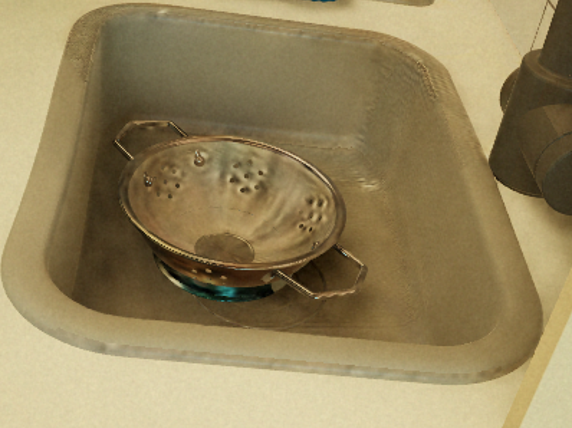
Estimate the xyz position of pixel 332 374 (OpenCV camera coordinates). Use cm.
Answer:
(1.4, 4.8, 28.0)

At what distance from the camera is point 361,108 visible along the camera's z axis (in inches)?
19.62

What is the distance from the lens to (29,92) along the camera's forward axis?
0.383 meters

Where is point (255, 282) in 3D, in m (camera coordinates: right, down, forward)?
(-0.013, 0.028, 0.384)

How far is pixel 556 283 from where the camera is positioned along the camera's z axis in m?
0.337

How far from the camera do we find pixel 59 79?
38.8cm

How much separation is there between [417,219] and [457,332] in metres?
0.087

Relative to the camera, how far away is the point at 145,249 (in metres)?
0.420

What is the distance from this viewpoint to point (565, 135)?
1.119 feet

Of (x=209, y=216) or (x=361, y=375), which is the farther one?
(x=209, y=216)

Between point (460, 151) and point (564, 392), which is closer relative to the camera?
point (564, 392)

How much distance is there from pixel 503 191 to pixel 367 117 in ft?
0.436

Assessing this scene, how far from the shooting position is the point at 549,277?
339mm

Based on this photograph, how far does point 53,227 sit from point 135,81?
0.600 feet

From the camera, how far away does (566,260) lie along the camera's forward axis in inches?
13.75

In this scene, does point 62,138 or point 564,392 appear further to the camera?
point 62,138

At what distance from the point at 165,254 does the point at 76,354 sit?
11.4 centimetres
